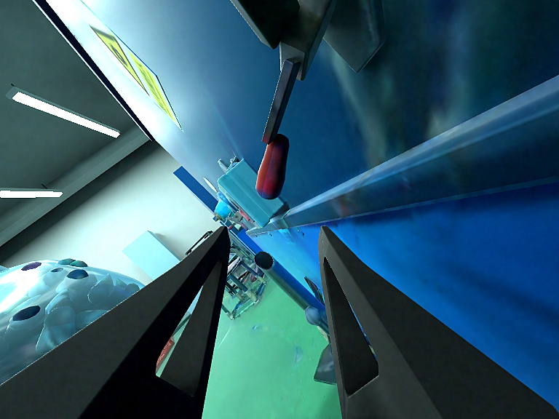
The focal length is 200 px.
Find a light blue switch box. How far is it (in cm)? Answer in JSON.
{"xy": [257, 212], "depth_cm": 28.6}
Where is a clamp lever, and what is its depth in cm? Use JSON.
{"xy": [272, 185], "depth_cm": 10.7}
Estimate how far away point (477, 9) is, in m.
0.057
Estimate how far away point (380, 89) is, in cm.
9.1
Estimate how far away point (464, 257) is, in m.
0.098
